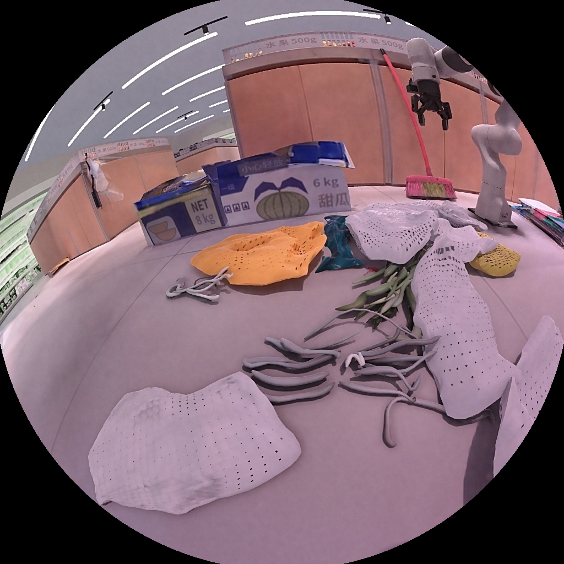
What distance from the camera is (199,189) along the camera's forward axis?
605mm

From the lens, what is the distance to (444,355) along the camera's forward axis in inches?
6.47

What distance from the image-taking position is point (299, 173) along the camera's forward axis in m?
0.566

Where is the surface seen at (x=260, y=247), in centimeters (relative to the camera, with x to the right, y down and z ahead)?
(-4.7, -7.4, 42.2)

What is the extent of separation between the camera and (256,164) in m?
0.550

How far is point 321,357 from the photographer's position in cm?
21.5

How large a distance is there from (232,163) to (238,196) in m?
0.117

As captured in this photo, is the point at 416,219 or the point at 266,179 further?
the point at 266,179

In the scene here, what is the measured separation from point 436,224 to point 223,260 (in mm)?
488

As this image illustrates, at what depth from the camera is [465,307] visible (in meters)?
0.191

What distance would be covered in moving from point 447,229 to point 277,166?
52.3 centimetres

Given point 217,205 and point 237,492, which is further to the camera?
point 217,205

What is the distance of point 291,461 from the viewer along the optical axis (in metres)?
0.129

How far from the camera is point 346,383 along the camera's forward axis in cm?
18.6

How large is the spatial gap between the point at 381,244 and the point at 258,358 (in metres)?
0.293

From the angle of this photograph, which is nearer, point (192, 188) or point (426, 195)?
point (192, 188)

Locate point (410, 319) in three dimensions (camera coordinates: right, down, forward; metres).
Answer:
(0.175, 0.052, 0.230)
